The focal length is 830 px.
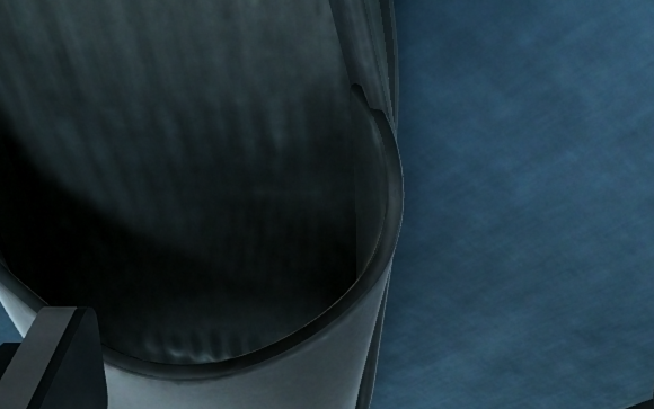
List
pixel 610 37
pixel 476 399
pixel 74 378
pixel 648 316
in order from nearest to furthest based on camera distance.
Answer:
pixel 74 378
pixel 610 37
pixel 648 316
pixel 476 399

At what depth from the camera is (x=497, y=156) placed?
0.213 meters

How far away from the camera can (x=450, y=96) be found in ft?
0.658

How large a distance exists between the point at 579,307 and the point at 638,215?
41 mm

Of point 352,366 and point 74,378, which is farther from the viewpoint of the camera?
point 352,366

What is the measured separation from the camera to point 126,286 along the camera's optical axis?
0.244 metres

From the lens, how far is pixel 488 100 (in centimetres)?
20.1

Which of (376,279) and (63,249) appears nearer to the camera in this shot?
(376,279)

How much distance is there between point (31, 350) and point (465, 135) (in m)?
0.130

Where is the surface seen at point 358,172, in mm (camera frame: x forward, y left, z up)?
(191, -7, 7)

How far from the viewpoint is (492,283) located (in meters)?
0.249

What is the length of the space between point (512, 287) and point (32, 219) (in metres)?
0.140

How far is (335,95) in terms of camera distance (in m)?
0.184

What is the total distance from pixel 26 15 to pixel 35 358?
0.093 metres

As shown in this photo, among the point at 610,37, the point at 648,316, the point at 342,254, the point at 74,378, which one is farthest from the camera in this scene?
the point at 648,316

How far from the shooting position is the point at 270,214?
216 mm

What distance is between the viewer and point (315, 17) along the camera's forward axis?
168 mm

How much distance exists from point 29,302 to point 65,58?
0.176ft

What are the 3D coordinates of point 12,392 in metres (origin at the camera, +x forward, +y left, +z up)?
(0.101, 0.038, -0.023)

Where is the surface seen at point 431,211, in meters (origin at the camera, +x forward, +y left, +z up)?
(0.229, -0.029, -0.002)

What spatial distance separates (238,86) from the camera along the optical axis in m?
0.184

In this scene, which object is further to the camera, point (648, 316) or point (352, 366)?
point (648, 316)

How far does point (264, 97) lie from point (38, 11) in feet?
0.166
